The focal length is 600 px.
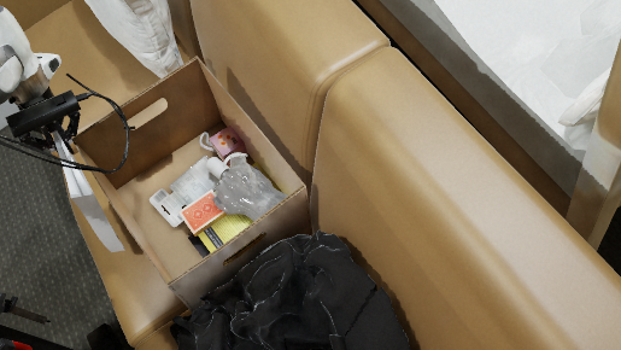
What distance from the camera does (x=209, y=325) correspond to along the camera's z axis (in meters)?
1.13

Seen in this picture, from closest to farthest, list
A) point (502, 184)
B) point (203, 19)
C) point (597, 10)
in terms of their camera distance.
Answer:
point (502, 184)
point (597, 10)
point (203, 19)

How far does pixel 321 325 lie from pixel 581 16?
73.3 cm

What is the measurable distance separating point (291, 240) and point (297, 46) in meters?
0.36

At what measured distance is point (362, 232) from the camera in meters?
1.02

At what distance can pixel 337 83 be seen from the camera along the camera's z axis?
3.252 feet

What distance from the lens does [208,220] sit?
4.280 feet

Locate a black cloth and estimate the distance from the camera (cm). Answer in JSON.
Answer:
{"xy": [322, 302], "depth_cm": 98.7}

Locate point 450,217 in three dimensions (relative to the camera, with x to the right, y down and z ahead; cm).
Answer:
(19.1, 5.9, 83.6)

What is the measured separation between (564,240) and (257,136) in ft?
2.09

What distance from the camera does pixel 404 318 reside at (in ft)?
3.24

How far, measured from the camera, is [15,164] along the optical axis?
7.412ft

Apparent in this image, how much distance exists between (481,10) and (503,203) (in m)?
0.53

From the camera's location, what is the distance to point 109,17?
1.48 metres

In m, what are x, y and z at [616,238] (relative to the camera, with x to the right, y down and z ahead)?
(0.786, 0.165, 1.605)

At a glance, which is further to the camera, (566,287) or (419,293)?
(419,293)

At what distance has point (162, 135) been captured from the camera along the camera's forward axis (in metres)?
1.38

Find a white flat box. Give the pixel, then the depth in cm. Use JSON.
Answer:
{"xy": [75, 187], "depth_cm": 116.5}
